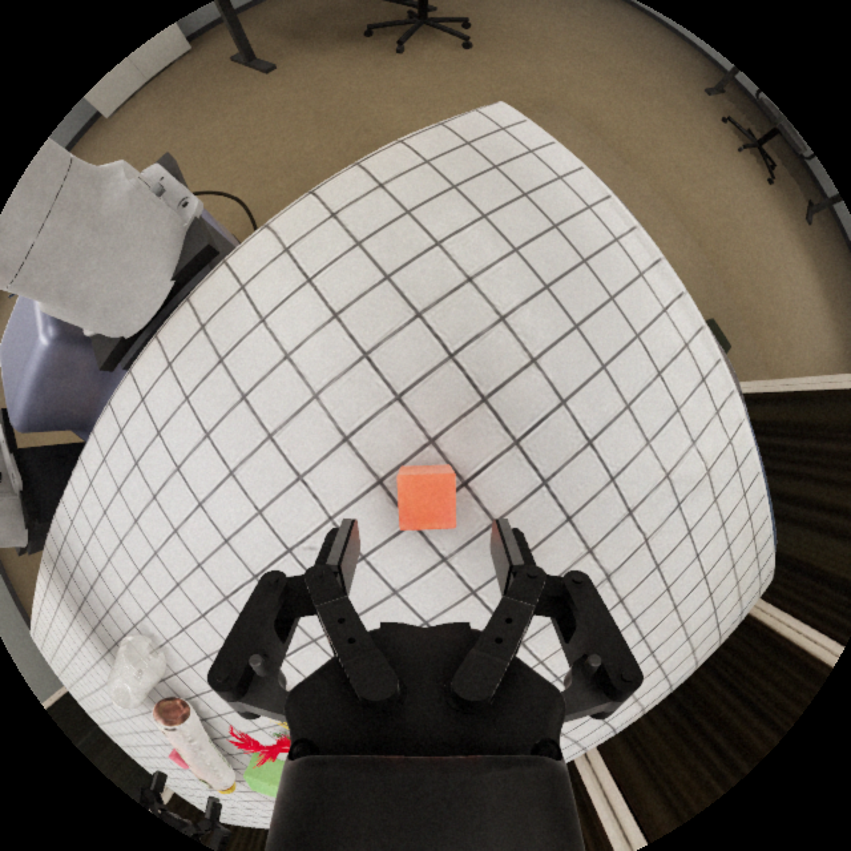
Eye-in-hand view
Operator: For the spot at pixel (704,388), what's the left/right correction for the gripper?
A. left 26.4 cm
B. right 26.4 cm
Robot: B
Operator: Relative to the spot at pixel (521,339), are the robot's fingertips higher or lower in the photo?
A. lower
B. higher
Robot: A
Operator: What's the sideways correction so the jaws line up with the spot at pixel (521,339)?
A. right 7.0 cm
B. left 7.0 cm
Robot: A
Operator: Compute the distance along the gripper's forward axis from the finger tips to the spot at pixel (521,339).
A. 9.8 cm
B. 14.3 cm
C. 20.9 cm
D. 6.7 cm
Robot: A
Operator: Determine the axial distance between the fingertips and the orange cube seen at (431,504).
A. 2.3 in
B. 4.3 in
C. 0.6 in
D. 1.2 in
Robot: D
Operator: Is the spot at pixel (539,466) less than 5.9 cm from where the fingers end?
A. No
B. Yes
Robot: A
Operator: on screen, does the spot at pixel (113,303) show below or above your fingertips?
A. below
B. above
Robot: B
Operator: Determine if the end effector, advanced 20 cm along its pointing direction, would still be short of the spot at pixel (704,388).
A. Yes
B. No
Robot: B
